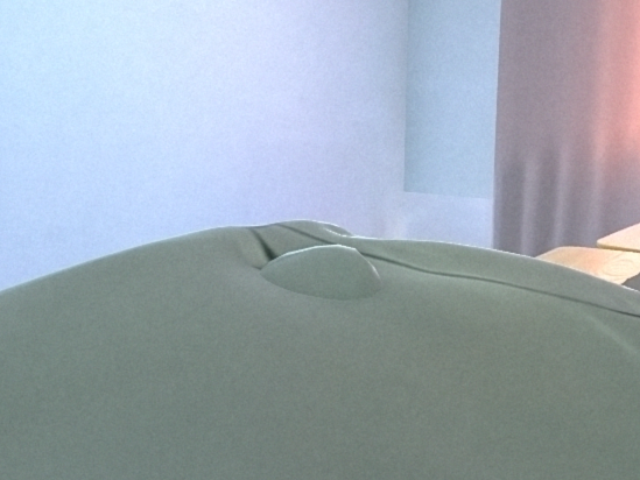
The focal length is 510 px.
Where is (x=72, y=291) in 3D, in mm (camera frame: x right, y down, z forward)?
(-108, 22, 236)

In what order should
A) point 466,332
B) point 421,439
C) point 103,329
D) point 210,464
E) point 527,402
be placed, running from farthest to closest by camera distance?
point 466,332, point 103,329, point 527,402, point 421,439, point 210,464

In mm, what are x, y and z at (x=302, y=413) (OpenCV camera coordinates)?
(-4, 46, 142)

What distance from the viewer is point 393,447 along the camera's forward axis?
134 millimetres

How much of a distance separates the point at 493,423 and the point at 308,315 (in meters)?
0.083

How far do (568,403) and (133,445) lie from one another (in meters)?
0.136

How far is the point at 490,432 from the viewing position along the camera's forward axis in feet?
0.498

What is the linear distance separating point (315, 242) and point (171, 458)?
22.3 centimetres

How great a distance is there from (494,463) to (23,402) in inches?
5.20

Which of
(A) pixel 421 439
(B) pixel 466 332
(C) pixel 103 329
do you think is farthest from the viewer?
(B) pixel 466 332

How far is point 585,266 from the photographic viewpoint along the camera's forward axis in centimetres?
78.5

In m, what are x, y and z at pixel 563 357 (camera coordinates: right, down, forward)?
(0.097, 0.046, 0.201)

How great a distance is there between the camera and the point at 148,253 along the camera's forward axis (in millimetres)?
274

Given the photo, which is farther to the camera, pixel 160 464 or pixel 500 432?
pixel 500 432

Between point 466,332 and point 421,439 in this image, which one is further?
point 466,332

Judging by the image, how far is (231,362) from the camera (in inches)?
6.50

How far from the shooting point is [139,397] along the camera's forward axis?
149 millimetres

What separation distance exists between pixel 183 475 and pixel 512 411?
102mm

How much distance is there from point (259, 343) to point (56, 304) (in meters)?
0.100

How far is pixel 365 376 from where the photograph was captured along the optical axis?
0.553ft

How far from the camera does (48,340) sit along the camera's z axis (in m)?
0.191

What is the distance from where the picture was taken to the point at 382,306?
23.3cm

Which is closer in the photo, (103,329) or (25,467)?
(25,467)
